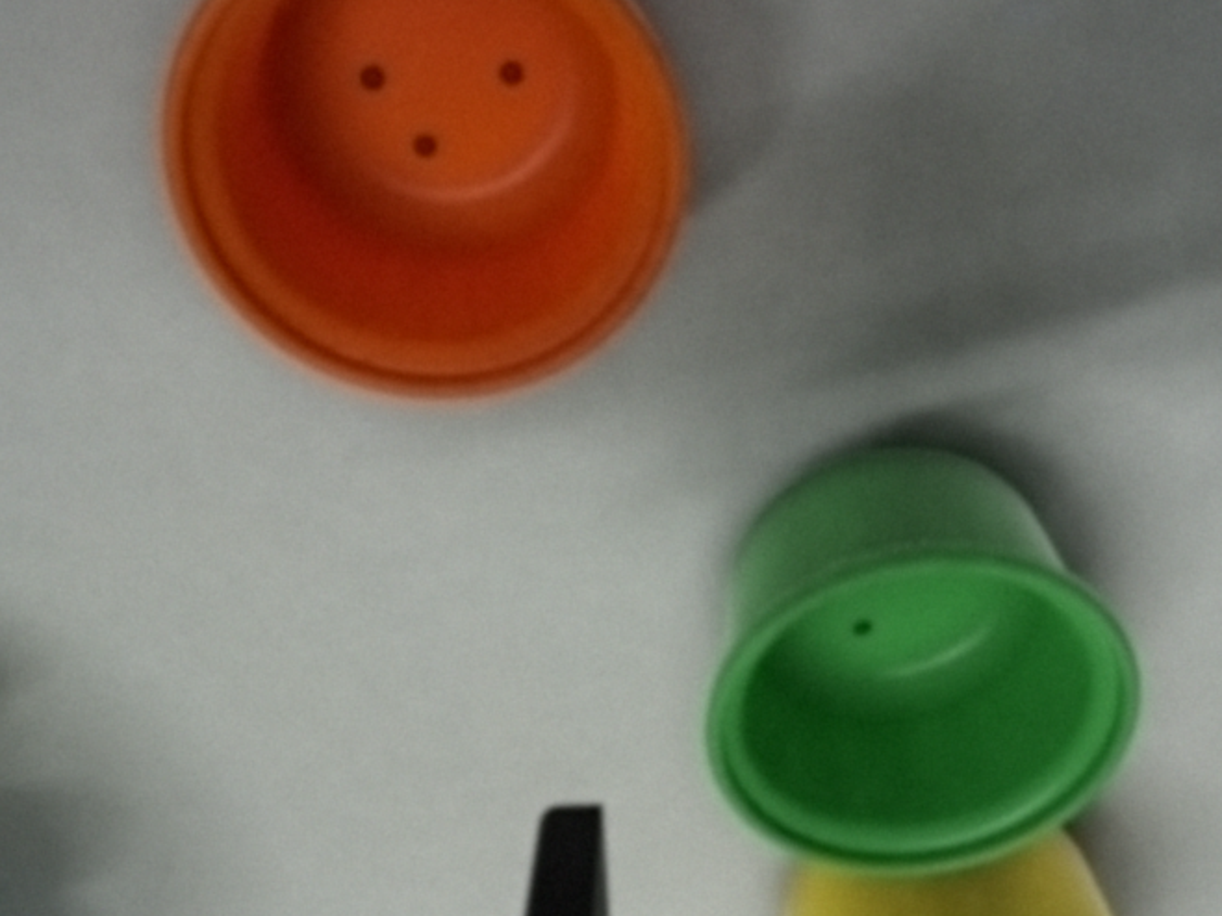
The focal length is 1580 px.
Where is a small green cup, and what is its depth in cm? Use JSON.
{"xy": [878, 614], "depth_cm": 23.7}
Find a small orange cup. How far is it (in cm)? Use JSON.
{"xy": [507, 141], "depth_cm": 19.0}
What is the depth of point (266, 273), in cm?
17.3
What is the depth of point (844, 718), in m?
0.241
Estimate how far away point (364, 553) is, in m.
0.230
